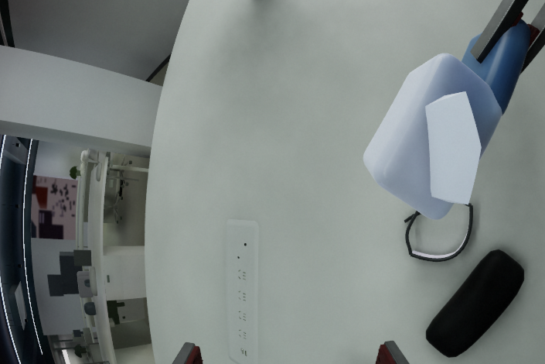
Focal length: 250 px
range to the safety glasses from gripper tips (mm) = 203
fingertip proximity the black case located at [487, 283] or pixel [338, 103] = black case located at [487, 283]
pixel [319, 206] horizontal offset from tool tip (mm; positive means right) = 48
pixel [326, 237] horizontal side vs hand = right
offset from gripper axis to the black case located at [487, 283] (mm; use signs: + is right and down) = 194, 14
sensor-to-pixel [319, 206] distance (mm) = 354
